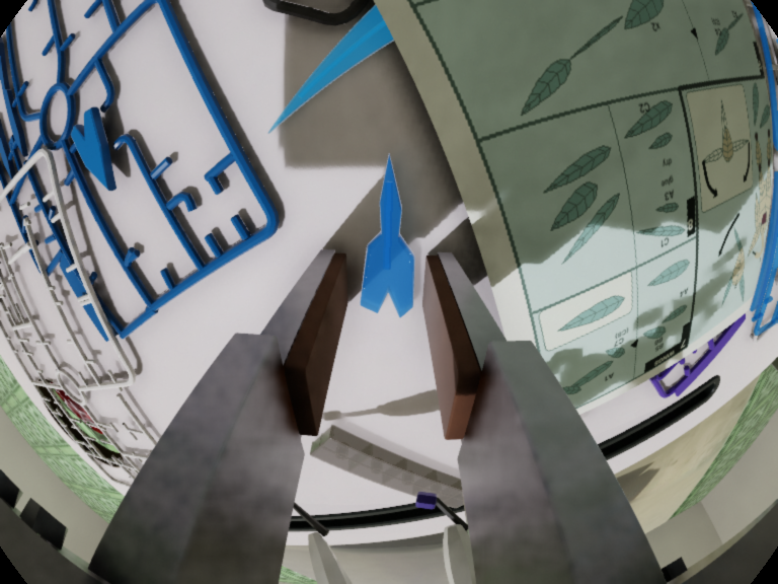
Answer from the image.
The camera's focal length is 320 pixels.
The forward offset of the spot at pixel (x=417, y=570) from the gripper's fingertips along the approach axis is 3.2 centimetres.
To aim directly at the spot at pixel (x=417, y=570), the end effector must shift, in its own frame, down.
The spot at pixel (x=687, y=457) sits 41.4 centimetres from the gripper's fingertips.
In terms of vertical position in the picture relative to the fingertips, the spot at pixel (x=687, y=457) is further down.
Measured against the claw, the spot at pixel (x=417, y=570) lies right.
